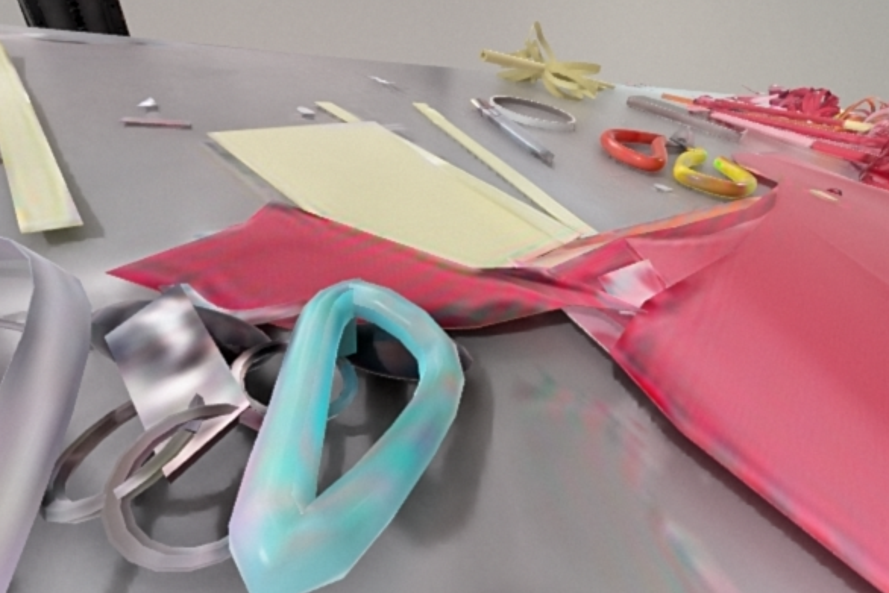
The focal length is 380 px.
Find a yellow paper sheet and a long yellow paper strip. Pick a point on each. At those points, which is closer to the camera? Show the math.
Yellow paper sheet: at (373, 161), depth ≈ 19.0 cm
Long yellow paper strip: at (44, 187), depth ≈ 11.8 cm
Compare the depths: 11.8 < 19.0
Closer: long yellow paper strip
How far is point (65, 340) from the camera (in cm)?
6.3
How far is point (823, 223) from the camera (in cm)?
22.8
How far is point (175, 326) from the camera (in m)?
0.072
